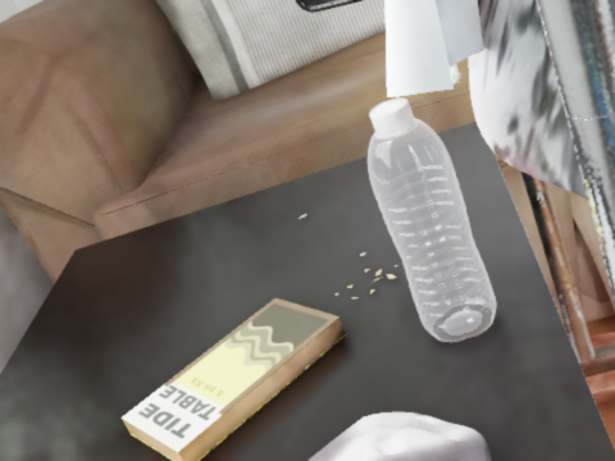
The image puts the book near (273, 347) at a depth of 73 centimetres.
The image puts the clear bottle near (451, 307) at a depth of 65 centimetres.
From the lens, the spot at pixel (227, 187) is about 124 centimetres away.
The camera sees the spot at pixel (168, 460) at a depth of 68 centimetres.
From the viewpoint of this photo, the spot at pixel (365, 260) is 85 centimetres away.
The spot at pixel (222, 228) has a depth from the camera of 105 centimetres.
